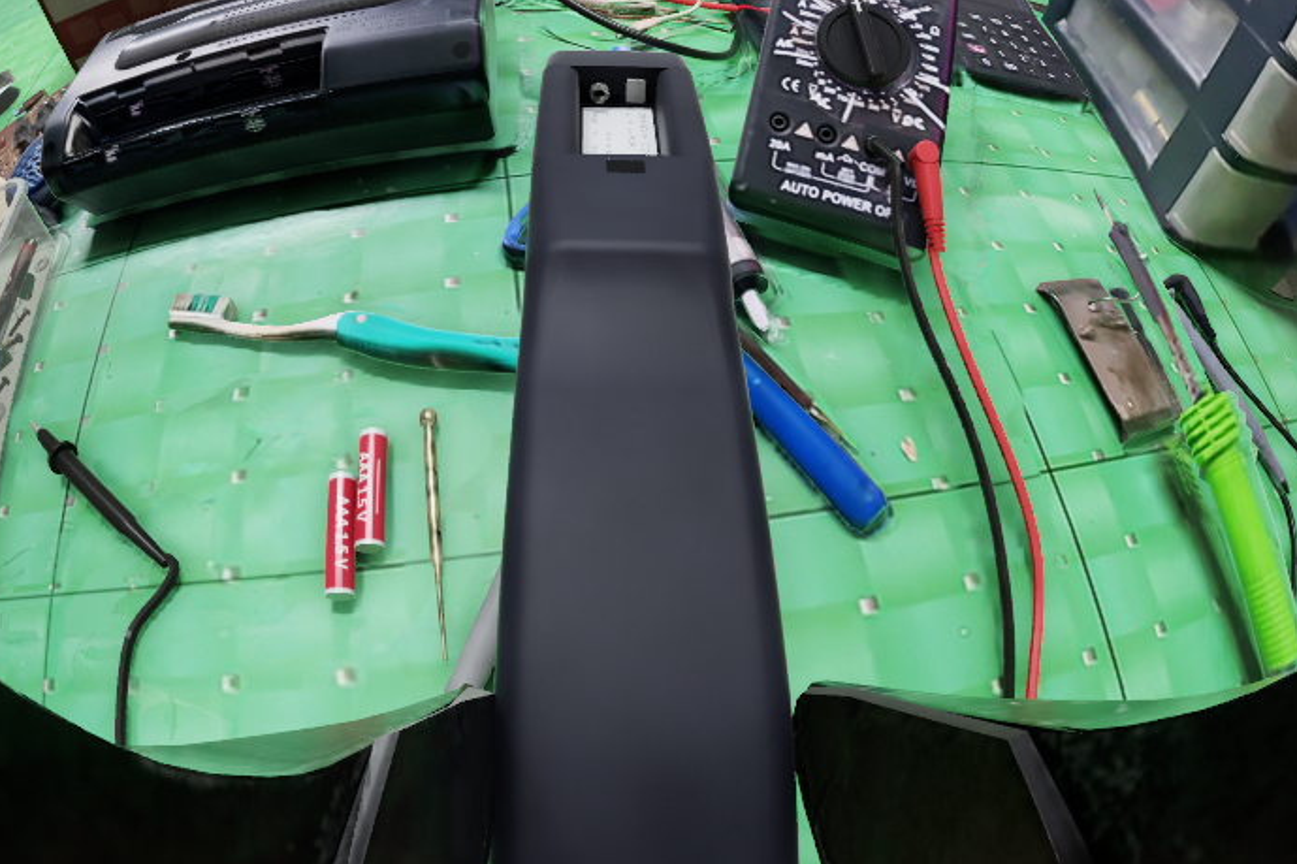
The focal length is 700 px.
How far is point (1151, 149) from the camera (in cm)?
29.6
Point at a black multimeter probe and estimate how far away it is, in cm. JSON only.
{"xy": [125, 524], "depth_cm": 21.8}
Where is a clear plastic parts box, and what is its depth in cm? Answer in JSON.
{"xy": [14, 234], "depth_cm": 25.0}
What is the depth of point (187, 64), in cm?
25.7
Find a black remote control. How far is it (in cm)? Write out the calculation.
Location: (646, 480)
Endpoints: (504, 505), (765, 505)
Size in pixels = 765 − 504 = 261 px
True size ≈ 4.5 cm
Distance from the camera = focal length × true size ÷ size in pixels = 700 × 4.5 ÷ 261 = 12.1 cm
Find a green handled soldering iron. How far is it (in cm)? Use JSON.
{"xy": [1215, 435], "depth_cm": 18.9}
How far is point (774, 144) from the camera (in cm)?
25.4
